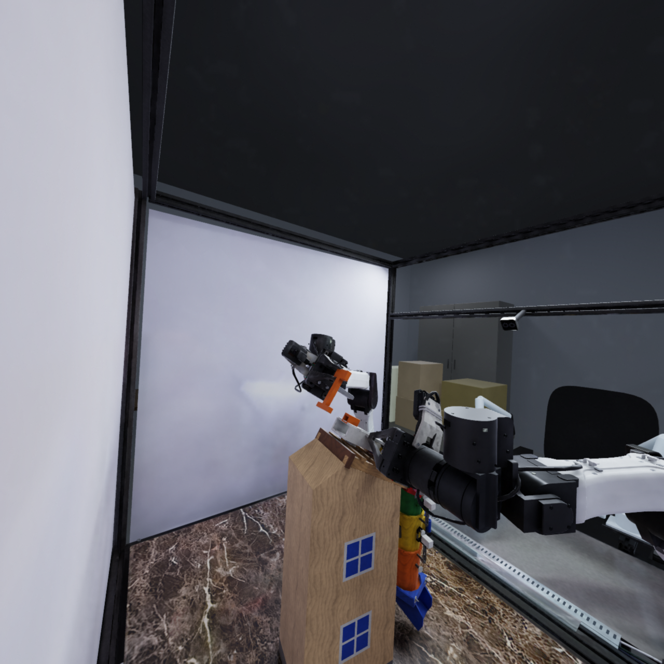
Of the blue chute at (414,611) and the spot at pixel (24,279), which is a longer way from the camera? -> the blue chute at (414,611)
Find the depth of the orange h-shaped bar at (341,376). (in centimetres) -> 48.2 centimeters
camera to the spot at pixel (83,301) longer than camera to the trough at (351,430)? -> no
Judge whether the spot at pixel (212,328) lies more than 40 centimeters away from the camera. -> yes
